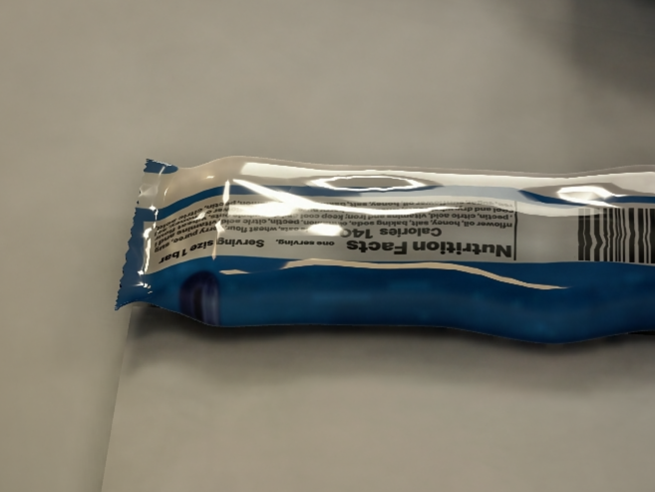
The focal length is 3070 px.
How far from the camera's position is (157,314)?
23.33 inches

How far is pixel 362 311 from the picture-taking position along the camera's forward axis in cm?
58.6

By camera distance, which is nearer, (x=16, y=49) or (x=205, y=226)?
(x=205, y=226)

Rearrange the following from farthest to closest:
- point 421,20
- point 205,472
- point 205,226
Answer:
point 421,20 → point 205,226 → point 205,472

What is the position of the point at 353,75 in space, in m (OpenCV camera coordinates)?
(0.006, -0.037, 0.665)

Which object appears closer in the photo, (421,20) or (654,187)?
(654,187)

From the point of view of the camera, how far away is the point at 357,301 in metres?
0.58

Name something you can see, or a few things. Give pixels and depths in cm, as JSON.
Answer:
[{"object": "snack bar wrapper", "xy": [244, 225], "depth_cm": 59.3}]

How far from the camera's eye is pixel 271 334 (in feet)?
1.93

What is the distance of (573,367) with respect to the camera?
57.9cm

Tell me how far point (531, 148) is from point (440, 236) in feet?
0.20

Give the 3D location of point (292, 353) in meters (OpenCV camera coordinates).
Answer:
(-0.007, 0.020, 0.583)

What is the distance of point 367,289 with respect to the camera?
583 millimetres

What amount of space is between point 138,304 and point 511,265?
0.07 m

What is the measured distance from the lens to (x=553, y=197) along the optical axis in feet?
1.97

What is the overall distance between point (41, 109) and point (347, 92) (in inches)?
2.58

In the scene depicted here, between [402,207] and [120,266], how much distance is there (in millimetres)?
58

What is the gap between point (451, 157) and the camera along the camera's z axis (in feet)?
2.10
